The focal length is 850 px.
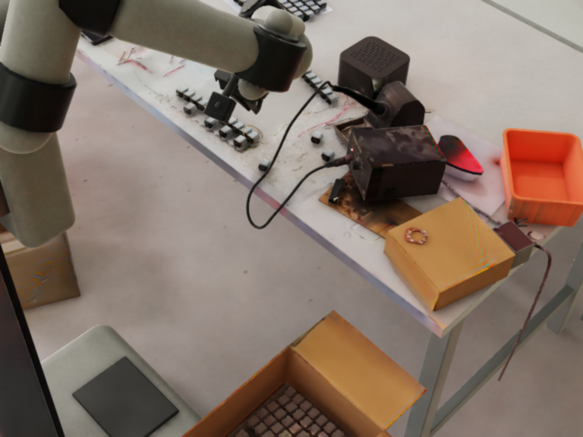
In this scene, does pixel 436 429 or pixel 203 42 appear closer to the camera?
pixel 203 42

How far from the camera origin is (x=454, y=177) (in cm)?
157.3

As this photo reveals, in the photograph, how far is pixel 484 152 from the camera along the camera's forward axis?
1624mm

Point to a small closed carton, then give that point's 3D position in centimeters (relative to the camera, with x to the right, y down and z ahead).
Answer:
[479,258], at (30.5, 6.5, 137.1)

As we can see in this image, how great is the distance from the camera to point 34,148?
101.3cm

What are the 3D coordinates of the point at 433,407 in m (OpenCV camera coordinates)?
(0.286, 0.382, 1.712)

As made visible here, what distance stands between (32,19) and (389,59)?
3.000 feet

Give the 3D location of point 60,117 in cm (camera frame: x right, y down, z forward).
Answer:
(-27.3, -11.9, 100.1)

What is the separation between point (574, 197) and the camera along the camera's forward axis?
1522 mm

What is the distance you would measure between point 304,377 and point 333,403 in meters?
0.071

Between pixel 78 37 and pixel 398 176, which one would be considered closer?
pixel 78 37

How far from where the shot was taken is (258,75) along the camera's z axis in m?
1.019

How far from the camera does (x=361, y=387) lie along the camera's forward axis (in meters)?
1.421

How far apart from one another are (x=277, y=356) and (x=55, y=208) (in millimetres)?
466

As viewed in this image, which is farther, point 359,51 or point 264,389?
point 359,51

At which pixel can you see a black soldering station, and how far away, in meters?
[414, 164], 1.473 meters

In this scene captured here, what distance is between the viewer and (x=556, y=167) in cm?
159.8

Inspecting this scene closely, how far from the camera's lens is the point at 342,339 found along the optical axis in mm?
1479

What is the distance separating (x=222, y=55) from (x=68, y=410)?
3.781 ft
